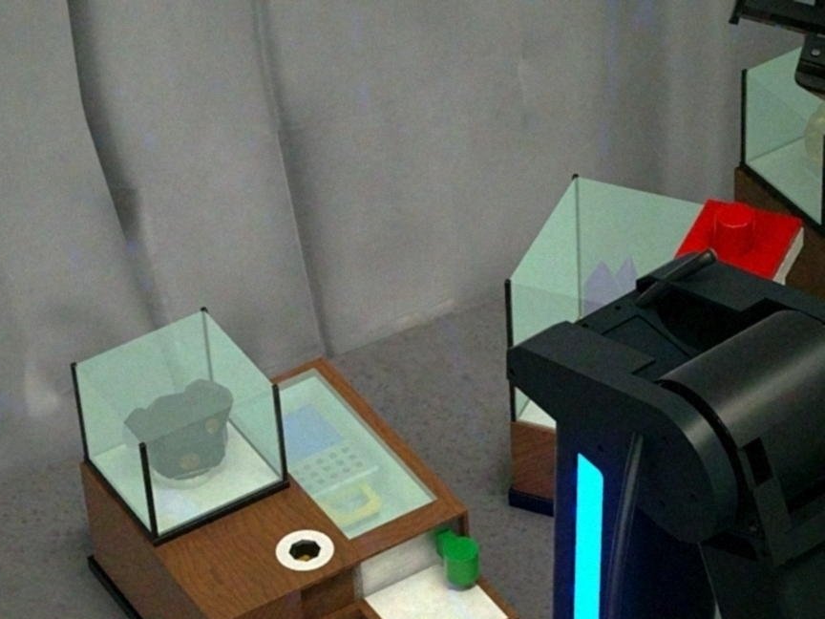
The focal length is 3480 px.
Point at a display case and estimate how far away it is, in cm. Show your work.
Location: (335, 569)
Edges: (103, 586), (403, 441)
Size in the image = √((403 - 103)² + (586 - 441)²) = 333 px
True size ≈ 18.5 cm
Depth = focal length × true size / size in the image = 3480 × 18.5 / 333 = 193.3 cm
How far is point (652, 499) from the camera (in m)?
1.240
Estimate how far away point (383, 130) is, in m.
1.990
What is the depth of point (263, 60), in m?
1.942
